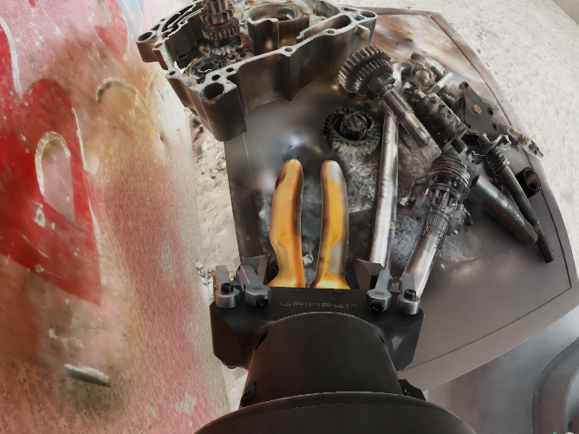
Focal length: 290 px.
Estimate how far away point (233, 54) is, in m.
0.295
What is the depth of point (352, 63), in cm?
23.3
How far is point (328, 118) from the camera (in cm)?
26.2
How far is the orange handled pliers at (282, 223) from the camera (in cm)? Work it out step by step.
Actual size ≈ 2.4 cm
Edge pixels: (270, 223), (300, 223)
Apparent size = 300 − 270 = 30 px
Depth = focal length × actual size ÷ apparent size = 290 × 2.4 ÷ 30 = 23.2 cm
